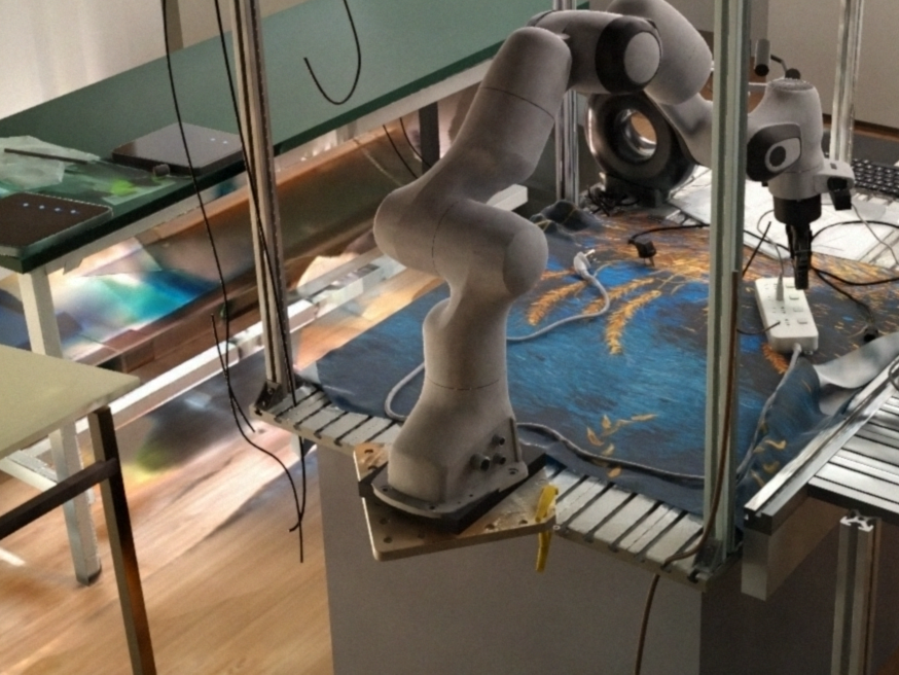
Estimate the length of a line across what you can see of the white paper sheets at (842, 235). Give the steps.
True size ≈ 9.7 cm
Edge pixels: (822, 231), (875, 243)
Size in pixels = √((875 − 822)² + (243 − 231)²) = 54 px
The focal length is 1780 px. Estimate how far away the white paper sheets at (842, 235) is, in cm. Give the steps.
Distance = focal length × true size ÷ size in pixels = 1780 × 9.7 ÷ 54 = 319.7 cm
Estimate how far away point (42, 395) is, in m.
2.95
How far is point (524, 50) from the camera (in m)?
2.31
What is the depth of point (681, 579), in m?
2.28
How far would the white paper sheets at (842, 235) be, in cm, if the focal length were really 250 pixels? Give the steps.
Distance = focal length × true size ÷ size in pixels = 250 × 9.7 ÷ 54 = 44.9 cm
